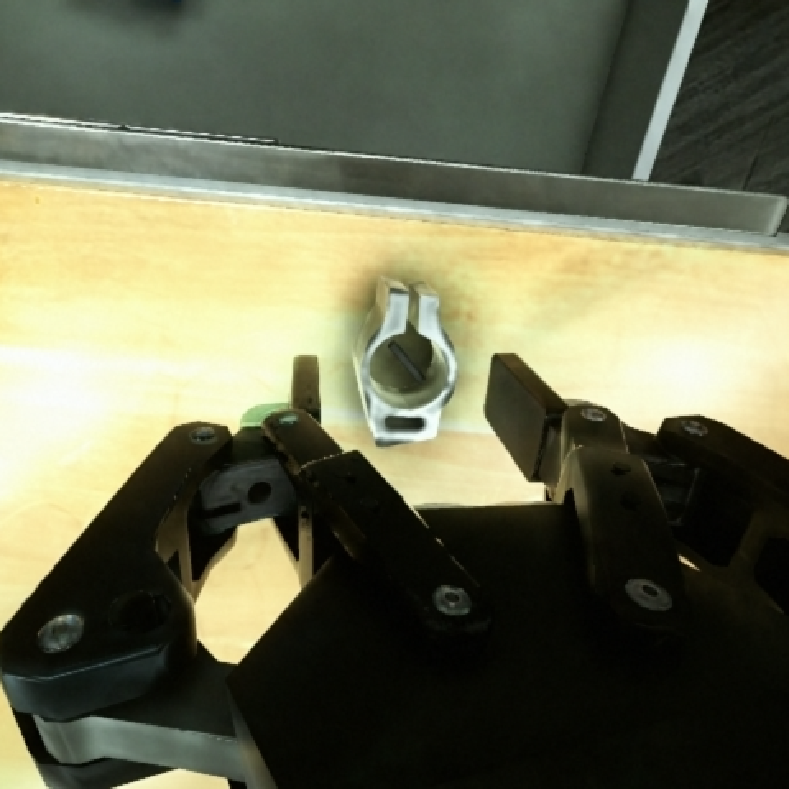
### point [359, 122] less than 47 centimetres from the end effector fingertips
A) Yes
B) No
A) Yes

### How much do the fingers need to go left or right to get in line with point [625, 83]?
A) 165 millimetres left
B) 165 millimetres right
B) 165 millimetres right

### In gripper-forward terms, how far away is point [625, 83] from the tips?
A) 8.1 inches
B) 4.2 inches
A) 8.1 inches

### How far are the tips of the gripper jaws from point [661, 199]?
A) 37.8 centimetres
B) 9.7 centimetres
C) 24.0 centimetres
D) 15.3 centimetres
D) 15.3 centimetres

